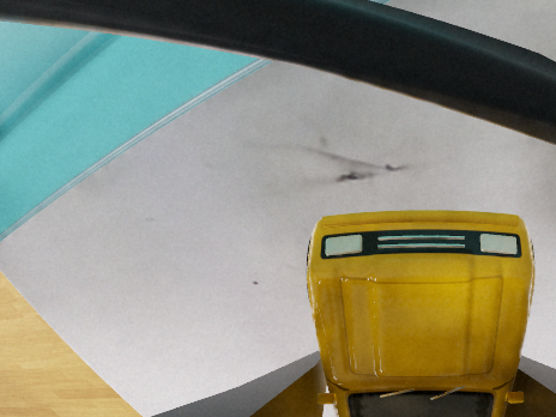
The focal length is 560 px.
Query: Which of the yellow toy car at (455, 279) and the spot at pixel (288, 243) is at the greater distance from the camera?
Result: spot at pixel (288, 243)
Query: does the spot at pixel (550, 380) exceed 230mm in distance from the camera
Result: No
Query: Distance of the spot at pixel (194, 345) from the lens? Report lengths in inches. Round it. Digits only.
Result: 14
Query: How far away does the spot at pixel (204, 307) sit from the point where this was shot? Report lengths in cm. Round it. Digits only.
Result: 32
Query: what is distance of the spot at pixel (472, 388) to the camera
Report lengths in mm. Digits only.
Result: 105
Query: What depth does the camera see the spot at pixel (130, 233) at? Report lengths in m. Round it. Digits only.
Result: 0.29
